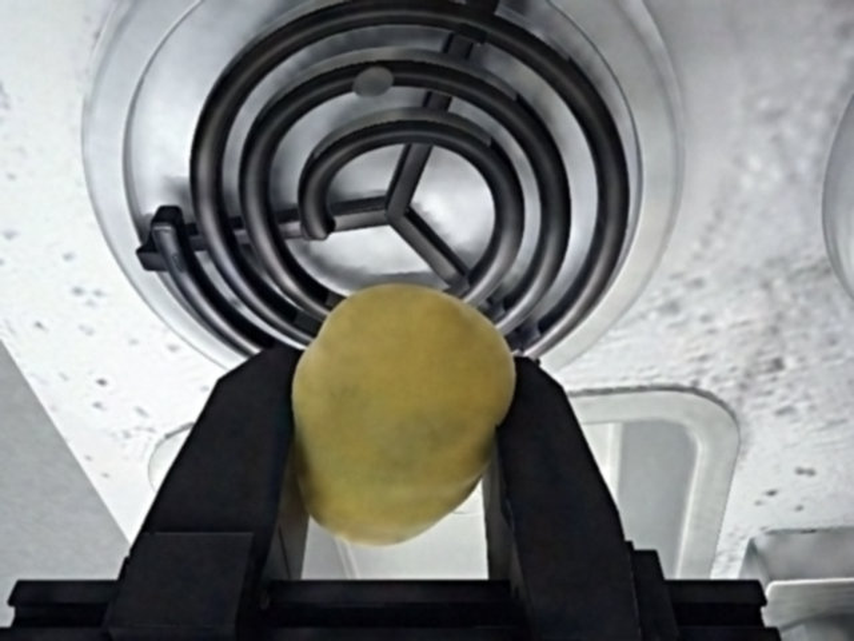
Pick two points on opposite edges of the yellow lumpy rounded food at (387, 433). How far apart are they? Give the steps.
Physical span ≈ 4.2 cm
Edge pixels: (352, 543), (434, 289)
Apparent span = √((434 - 352)² + (543 - 289)²) = 267 px
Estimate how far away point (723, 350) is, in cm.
21.0
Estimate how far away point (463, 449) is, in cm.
10.7
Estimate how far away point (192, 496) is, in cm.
10.3
